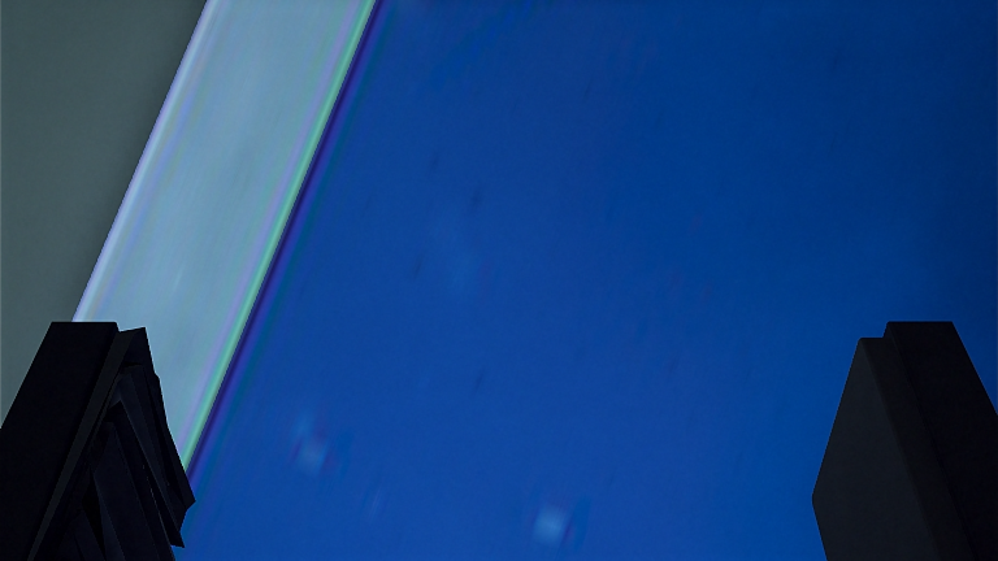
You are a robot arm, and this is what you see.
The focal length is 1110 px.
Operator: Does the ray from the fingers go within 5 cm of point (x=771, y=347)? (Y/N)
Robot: N
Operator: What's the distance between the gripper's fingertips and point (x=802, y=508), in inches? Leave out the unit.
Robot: 4.0
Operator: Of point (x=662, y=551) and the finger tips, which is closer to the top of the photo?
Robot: the finger tips
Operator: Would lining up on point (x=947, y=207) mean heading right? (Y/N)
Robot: Y
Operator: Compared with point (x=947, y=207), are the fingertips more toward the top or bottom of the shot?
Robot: bottom
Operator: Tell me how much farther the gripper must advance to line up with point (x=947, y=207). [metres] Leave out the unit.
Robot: 0.086
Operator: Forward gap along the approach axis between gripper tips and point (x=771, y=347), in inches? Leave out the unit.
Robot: 2.6
